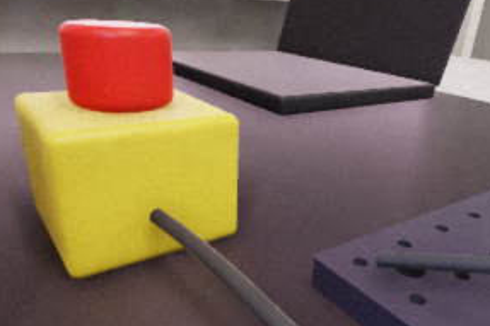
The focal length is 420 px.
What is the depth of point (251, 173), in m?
0.263
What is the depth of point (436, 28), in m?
0.527
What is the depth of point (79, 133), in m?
0.135
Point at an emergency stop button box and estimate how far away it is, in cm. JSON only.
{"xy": [130, 108], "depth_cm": 15.6}
